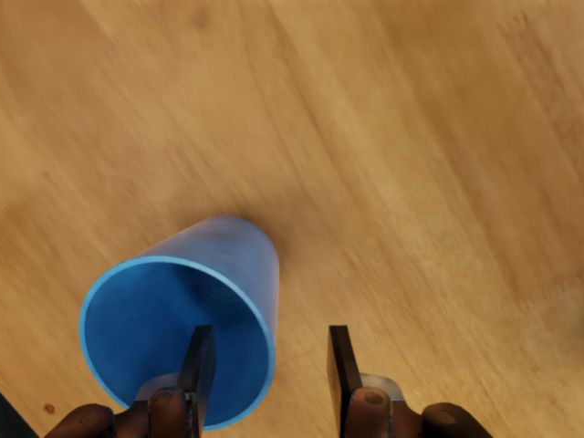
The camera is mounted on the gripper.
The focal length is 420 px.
**Question:** What's farther from the viewpoint: the spot at pixel (126, 394) or the spot at pixel (284, 51)?
**Answer:** the spot at pixel (284, 51)

**Question:** What is the depth value of the spot at pixel (58, 25)?
**Answer:** ~207 mm

**Question:** what is distance of the spot at pixel (203, 201) to the camera
**Answer:** ~227 mm

**Question:** Where along the depth axis is the spot at pixel (372, 307), counting from the camera?
**Answer:** ~234 mm

**Question:** If I drew a straight line from the spot at pixel (126, 394) to the spot at pixel (573, 245), how long would it be?
**Answer:** ~219 mm

**Question:** For this image, determine the depth of the spot at pixel (573, 245).
**Answer:** ~211 mm

